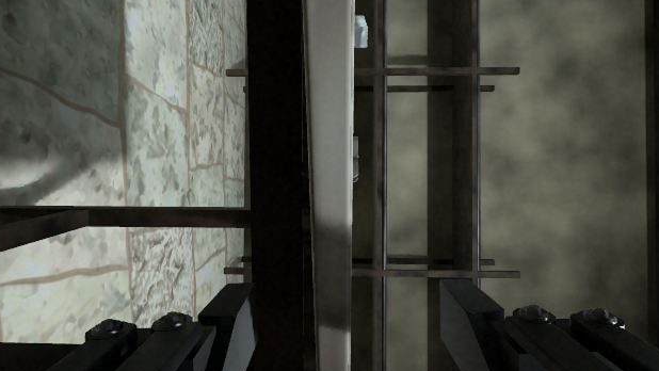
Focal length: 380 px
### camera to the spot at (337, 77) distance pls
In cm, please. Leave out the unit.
6.1

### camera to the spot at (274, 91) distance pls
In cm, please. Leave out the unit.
20.2

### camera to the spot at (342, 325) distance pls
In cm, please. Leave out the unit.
8.3

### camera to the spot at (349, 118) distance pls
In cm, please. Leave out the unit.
6.4

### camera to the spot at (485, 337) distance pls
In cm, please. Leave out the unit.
7.1

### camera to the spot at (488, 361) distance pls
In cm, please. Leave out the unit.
6.7

